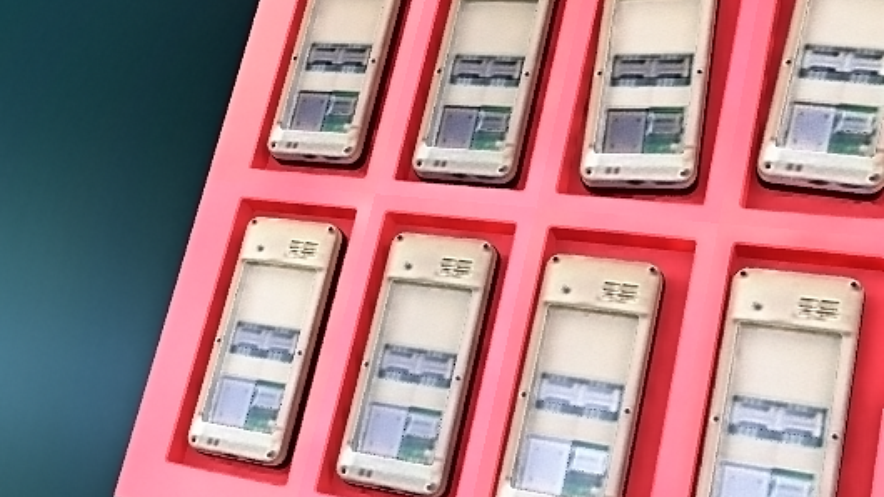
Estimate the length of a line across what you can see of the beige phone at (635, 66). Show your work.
Real size ≈ 4.9 cm
Endpoints: (595, 62), (712, 76)
Apparent size = √((712 − 595)² + (76 − 62)²) = 118 px
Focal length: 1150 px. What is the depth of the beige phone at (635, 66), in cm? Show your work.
Depth = focal length × real size / apparent size = 1150 × 4.9 / 118 = 47.8 cm
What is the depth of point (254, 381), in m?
0.518
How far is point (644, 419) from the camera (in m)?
0.461
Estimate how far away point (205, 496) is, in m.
0.504
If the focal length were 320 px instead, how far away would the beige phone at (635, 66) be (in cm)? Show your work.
Depth = focal length × real size / apparent size = 320 × 4.9 / 118 = 13.3 cm
